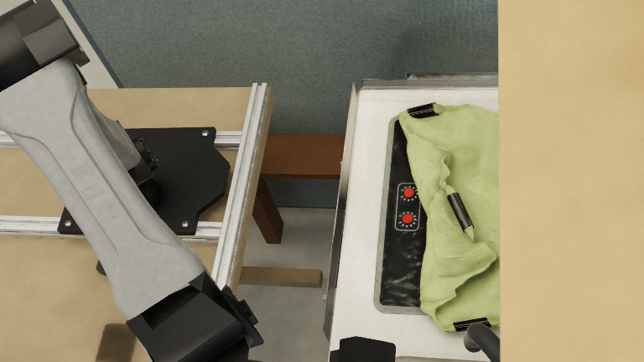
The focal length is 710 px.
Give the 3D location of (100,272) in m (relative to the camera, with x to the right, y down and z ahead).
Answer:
(-0.270, 0.112, 0.860)

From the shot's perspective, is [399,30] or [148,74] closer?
[399,30]

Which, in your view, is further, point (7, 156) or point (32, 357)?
point (7, 156)

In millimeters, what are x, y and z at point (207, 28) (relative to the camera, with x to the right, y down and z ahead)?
(-170, -227, 1052)

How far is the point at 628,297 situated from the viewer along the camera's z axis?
34.7 cm

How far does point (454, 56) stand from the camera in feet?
3.41

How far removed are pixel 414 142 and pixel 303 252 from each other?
2.018 ft

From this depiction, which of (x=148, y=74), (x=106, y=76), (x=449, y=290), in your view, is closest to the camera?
(x=449, y=290)

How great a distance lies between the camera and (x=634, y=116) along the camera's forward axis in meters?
0.40

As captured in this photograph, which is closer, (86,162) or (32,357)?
(86,162)

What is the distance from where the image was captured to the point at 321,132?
125.3 centimetres

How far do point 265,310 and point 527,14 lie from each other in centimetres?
106.5

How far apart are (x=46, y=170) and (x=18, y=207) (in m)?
0.52

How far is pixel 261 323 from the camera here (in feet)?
4.62

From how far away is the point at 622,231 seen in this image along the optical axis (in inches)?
14.39

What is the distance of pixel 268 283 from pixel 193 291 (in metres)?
0.92

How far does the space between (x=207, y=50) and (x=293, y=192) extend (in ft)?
1.43

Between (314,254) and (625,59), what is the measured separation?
1089mm

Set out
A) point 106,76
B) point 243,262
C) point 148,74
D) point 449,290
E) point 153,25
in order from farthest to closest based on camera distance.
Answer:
point 106,76
point 243,262
point 148,74
point 153,25
point 449,290

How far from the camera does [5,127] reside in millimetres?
476

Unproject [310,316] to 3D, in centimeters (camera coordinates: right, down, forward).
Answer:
(-2.2, 26.8, 139.9)

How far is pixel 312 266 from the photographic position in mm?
1455

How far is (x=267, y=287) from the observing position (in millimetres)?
1448
